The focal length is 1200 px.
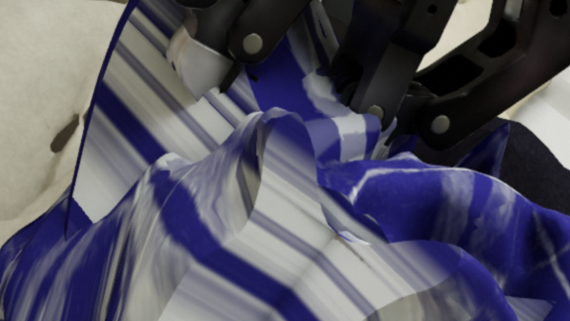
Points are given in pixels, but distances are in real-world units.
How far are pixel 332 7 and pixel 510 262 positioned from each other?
505mm

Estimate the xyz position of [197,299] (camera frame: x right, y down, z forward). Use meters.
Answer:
(-0.019, 0.030, 0.260)

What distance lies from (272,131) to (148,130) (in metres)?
0.07

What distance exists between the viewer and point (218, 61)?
300 mm

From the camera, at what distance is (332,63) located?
0.33m

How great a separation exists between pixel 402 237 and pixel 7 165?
0.46 metres

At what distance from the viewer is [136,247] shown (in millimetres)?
279

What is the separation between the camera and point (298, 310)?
264 mm

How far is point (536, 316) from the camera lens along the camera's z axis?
294 mm

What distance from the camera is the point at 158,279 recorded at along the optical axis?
0.26 m

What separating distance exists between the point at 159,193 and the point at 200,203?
21 millimetres

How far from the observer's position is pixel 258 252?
260 mm

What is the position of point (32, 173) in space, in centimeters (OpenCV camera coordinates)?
(-14.6, 0.8, 70.9)

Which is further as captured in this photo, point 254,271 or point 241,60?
point 241,60

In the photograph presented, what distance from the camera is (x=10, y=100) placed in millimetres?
706

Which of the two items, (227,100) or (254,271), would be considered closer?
(254,271)

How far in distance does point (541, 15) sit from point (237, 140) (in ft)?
0.32

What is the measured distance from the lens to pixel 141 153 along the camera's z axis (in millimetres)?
307

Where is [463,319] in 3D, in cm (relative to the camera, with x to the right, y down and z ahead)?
(3.8, 3.3, 24.9)
